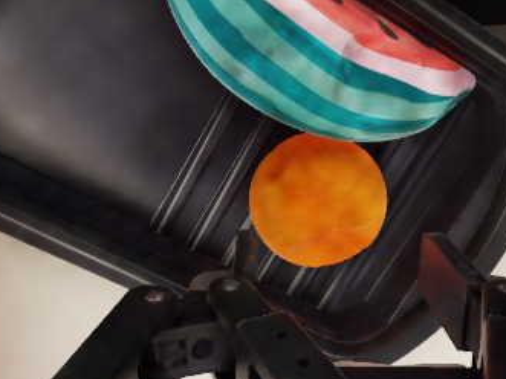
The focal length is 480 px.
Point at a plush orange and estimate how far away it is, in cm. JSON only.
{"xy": [327, 214], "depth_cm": 17.4}
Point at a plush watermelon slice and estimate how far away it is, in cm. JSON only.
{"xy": [265, 22], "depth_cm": 14.9}
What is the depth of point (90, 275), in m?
0.22
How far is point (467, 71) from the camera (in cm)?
18.5
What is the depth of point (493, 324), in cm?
10.0
